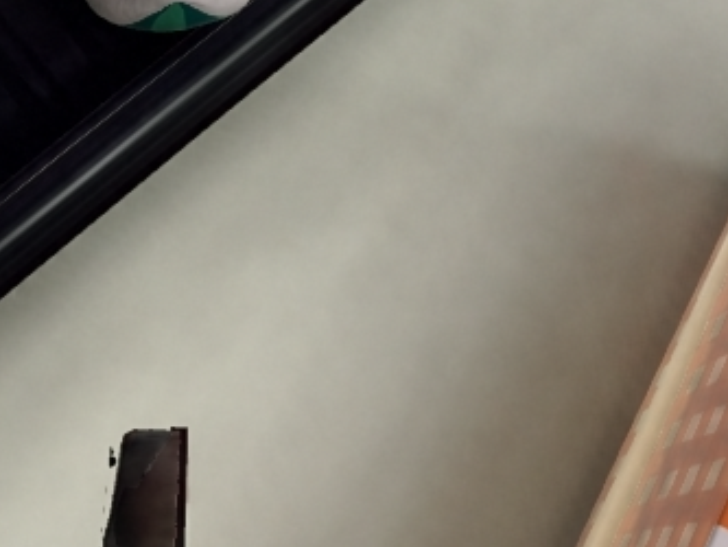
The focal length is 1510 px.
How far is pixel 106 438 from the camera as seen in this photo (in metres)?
0.303

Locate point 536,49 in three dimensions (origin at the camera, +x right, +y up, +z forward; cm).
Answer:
(3.8, 5.0, 33.6)

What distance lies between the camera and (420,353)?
0.321 metres

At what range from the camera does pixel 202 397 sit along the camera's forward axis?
309mm

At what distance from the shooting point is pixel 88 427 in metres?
0.302

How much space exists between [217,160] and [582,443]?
9.8 centimetres

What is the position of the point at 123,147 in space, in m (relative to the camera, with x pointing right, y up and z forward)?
(-0.045, 0.023, 0.280)

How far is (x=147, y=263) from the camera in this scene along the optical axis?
309 millimetres

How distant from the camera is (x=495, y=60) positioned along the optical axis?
0.333 metres

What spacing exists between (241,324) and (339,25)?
2.70 inches

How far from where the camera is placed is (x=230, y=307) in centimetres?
31.2

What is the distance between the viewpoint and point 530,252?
0.330m

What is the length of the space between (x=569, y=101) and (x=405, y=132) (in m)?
0.038

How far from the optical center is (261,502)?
12.17 inches

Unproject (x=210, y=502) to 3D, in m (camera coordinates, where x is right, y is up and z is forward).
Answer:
(-0.031, -0.046, 0.307)
